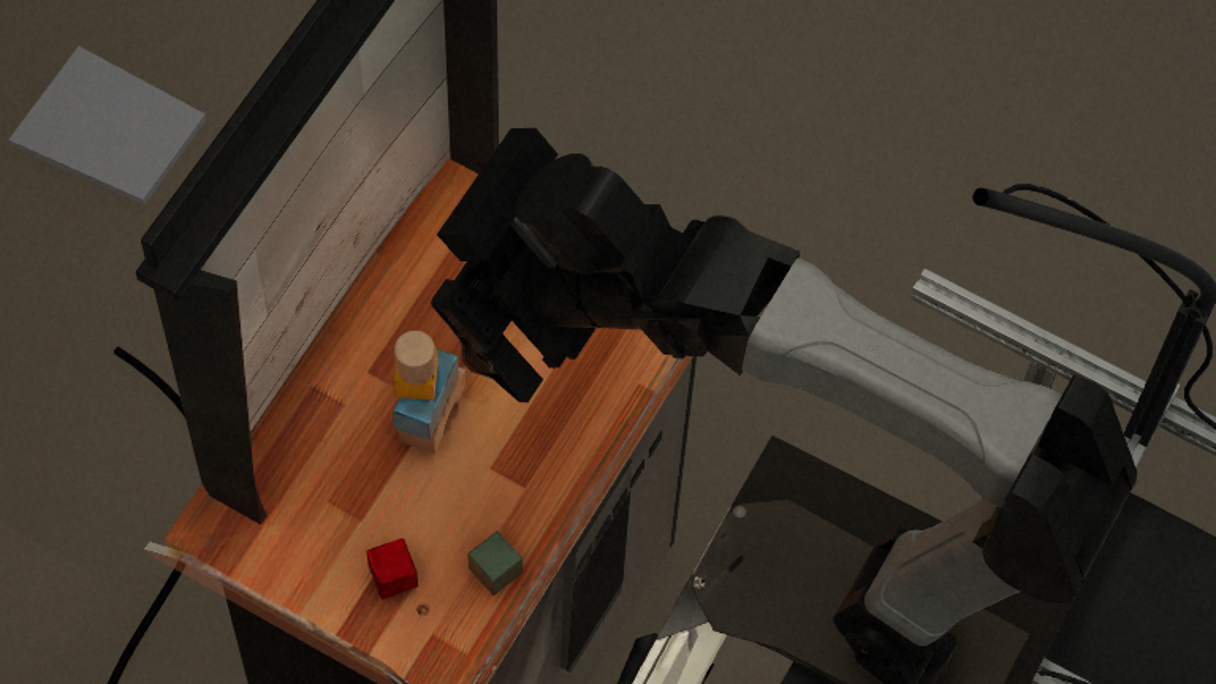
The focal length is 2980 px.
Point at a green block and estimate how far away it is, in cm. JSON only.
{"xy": [488, 556], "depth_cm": 215.7}
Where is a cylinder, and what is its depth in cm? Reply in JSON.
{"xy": [418, 349], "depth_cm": 212.9}
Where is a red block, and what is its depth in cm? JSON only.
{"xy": [396, 572], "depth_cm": 214.9}
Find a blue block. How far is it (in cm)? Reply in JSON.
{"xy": [410, 418], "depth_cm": 217.1}
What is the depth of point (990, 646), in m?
2.140
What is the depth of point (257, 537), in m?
2.190
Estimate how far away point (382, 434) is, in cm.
222.9
